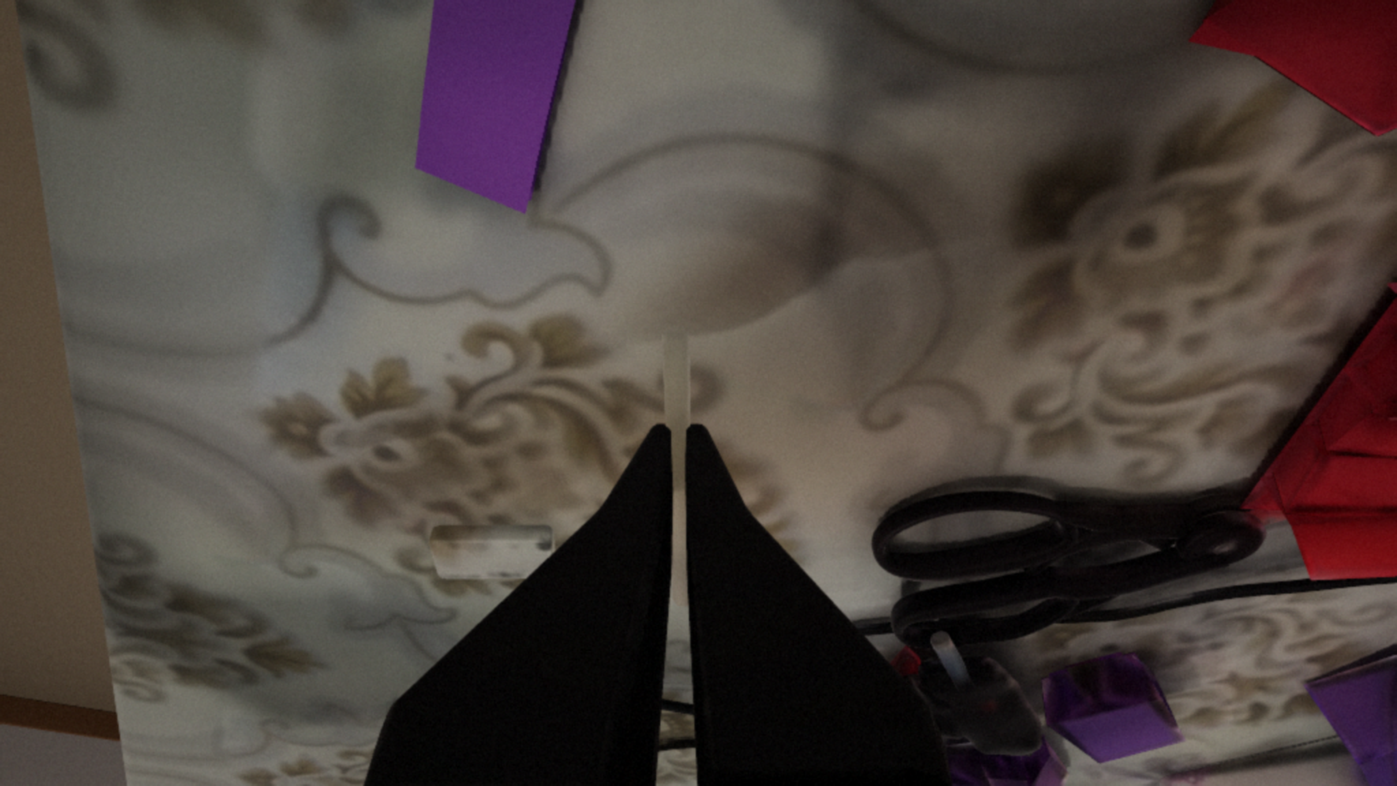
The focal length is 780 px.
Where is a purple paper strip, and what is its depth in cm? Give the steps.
Position in the image: (482, 101)
Edge pixels: (424, 83), (552, 107)
Apparent span = √((552 - 424)² + (107 - 83)²) = 130 px
Actual span ≈ 2.7 cm
Distance = focal length · actual span / apparent span = 780 · 2.7 / 130 = 16.2 cm
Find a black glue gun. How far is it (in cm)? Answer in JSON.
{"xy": [988, 707], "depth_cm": 31.6}
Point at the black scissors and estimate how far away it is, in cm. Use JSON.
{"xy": [1221, 524], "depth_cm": 24.8}
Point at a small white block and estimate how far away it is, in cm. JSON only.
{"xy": [457, 558], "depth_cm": 27.1}
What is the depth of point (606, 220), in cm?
18.5
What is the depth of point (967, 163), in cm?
17.5
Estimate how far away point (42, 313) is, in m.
1.163
